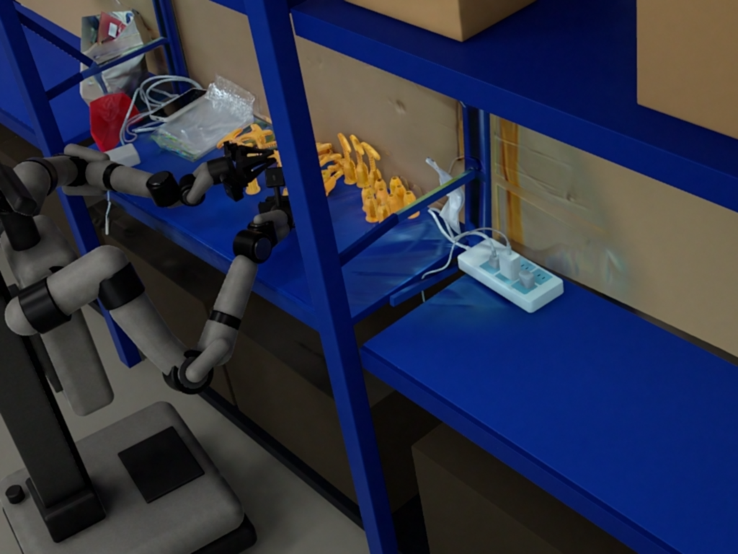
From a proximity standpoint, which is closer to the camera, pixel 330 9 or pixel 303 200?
pixel 330 9

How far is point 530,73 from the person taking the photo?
4.817ft

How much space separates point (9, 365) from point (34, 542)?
19.73 inches

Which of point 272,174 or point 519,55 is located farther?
point 272,174

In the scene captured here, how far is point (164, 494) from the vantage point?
2647 mm

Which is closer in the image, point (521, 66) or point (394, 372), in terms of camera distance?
point (521, 66)

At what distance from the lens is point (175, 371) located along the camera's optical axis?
2229mm

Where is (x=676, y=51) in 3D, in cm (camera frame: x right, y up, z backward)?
(34.4, 25.2, -127.8)

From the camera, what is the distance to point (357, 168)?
257.8 centimetres

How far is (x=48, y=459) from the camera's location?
2.489m

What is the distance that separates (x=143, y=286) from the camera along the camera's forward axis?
219.8cm

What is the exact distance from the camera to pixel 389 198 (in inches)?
96.43

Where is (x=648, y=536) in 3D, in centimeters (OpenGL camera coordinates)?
(42.0, -39.0, -171.7)

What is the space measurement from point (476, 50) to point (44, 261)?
1.066m

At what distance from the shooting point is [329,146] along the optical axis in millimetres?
2672

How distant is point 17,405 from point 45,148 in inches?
31.40

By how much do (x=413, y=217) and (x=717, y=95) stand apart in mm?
1242
